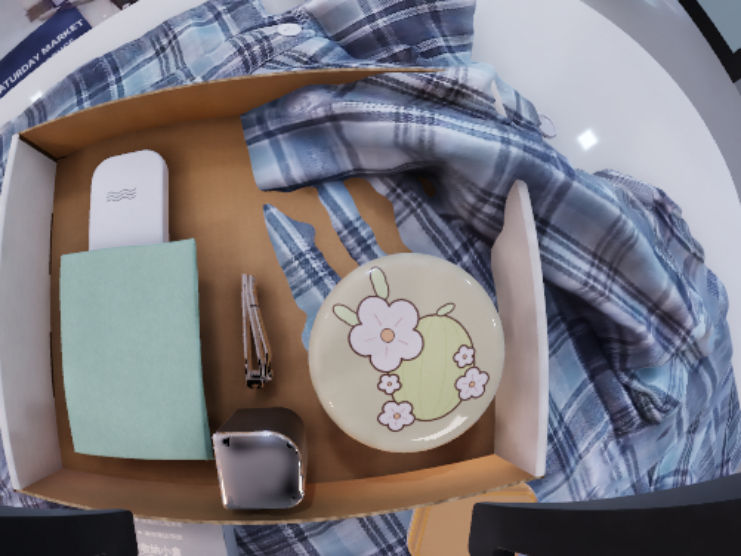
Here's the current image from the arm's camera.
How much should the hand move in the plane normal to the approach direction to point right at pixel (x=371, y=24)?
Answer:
The gripper should go 3.2 centimetres right and 20.3 centimetres up.
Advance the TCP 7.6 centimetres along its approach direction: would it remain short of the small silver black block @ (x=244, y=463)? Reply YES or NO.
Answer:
NO.
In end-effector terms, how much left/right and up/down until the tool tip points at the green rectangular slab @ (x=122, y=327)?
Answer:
Roughly 8.2 centimetres left and 5.0 centimetres up.
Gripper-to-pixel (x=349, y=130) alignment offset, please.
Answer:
It needs 1.8 centimetres right and 13.7 centimetres up.
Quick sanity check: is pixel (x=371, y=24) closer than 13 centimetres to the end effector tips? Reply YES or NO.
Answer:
NO.
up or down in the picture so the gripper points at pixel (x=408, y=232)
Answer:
Move the hand up.
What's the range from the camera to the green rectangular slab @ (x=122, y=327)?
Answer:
15.8 centimetres from the camera.
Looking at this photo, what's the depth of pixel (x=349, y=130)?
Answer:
Depth: 16.5 centimetres.
